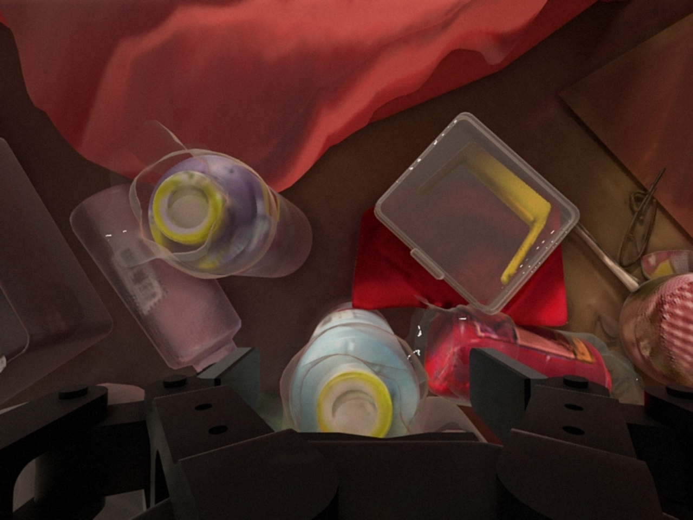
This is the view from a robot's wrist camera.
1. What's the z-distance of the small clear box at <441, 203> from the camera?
Approx. 184 mm
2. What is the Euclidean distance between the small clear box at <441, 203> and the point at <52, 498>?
Approx. 178 mm
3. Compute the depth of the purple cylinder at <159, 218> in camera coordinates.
Approx. 119 mm
